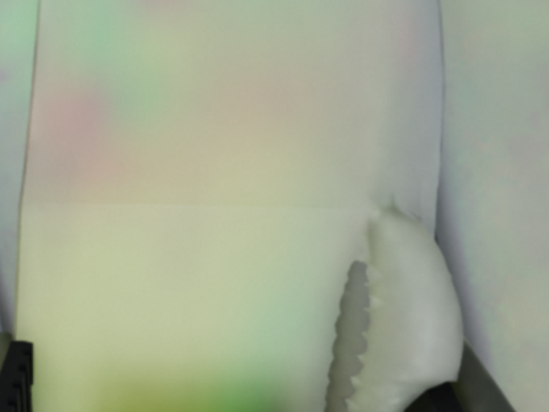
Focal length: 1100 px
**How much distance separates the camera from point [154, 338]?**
Point [154, 338] sits about 6 inches away.

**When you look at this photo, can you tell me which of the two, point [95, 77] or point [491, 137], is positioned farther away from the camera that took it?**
Point [491, 137] is further away.

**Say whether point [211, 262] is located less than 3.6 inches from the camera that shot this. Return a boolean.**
False

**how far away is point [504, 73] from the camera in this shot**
It's roughly 9 inches from the lens.

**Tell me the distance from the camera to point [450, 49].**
9 inches.

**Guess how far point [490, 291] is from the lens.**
About 9 inches.

